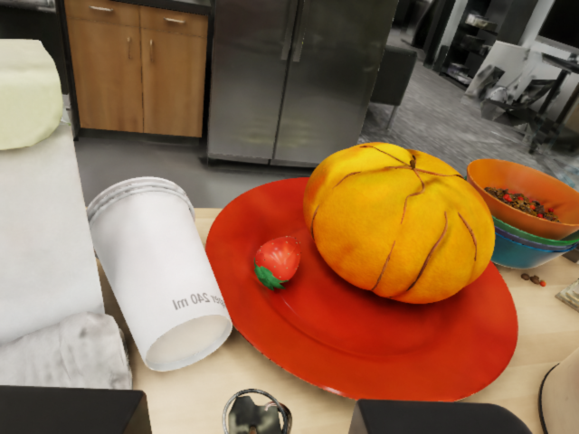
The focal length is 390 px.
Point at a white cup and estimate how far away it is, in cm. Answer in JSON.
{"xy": [177, 305], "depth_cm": 22.3}
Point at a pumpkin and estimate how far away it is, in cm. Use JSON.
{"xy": [431, 219], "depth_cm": 26.4}
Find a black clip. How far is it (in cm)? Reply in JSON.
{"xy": [257, 416], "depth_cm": 15.2}
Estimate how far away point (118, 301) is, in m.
0.245
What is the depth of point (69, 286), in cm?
21.4
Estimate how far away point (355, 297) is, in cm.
32.6
